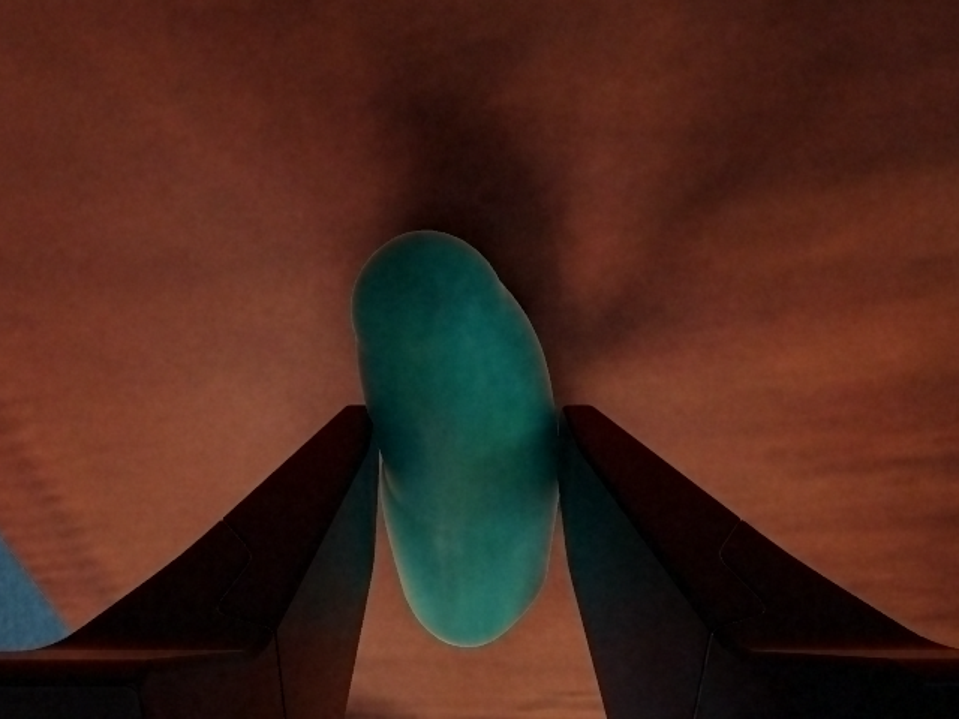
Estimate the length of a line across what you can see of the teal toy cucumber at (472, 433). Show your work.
True span ≈ 2.3 cm
Endpoints: (379, 450), (555, 419)
Apparent span = sqrt((555 - 379)^2 + (450 - 419)^2) = 179 px
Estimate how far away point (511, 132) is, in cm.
10.5
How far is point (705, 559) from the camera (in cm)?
7.8
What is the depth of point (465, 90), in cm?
10.2
